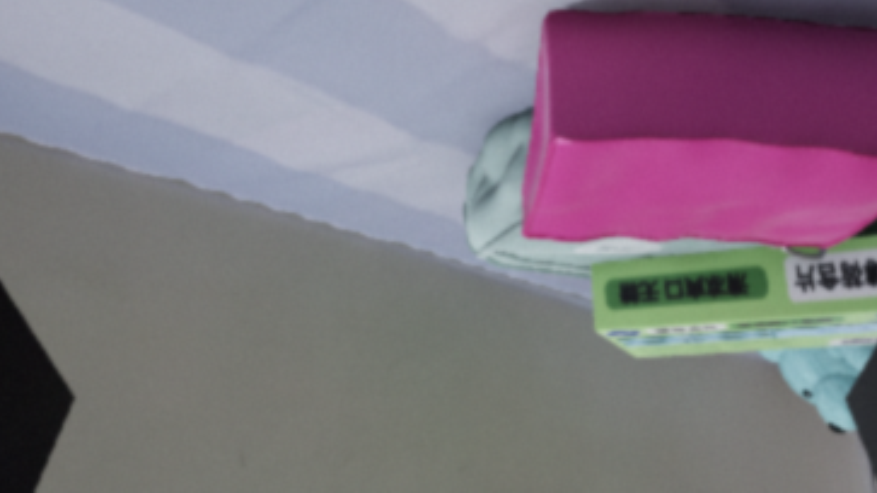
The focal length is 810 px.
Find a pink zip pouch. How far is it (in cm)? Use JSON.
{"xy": [680, 167], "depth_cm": 19.6}
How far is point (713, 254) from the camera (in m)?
0.282
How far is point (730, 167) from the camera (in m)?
0.195
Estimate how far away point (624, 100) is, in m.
0.193
